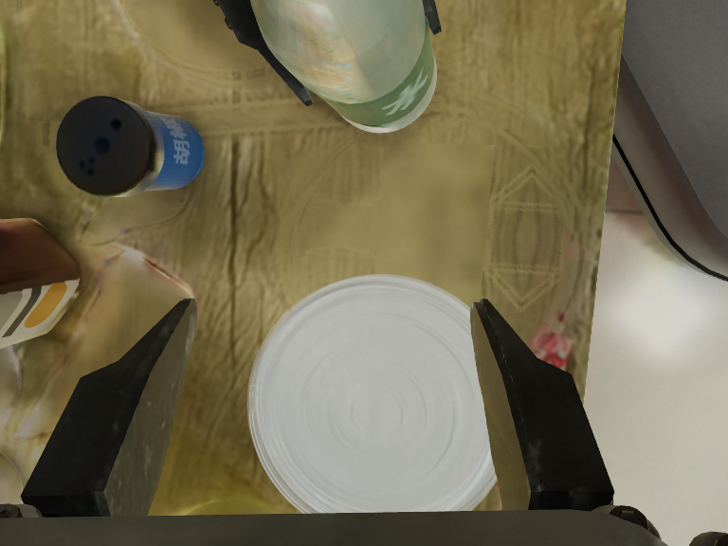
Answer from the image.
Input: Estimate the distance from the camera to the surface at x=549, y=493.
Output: Roughly 10.2 cm from the viewpoint.
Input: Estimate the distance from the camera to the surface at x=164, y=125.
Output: Roughly 35.0 cm from the viewpoint.
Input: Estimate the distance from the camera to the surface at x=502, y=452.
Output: Roughly 12.3 cm from the viewpoint.
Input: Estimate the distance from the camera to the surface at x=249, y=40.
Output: Roughly 26.9 cm from the viewpoint.
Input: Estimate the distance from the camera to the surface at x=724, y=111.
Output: Roughly 71.9 cm from the viewpoint.
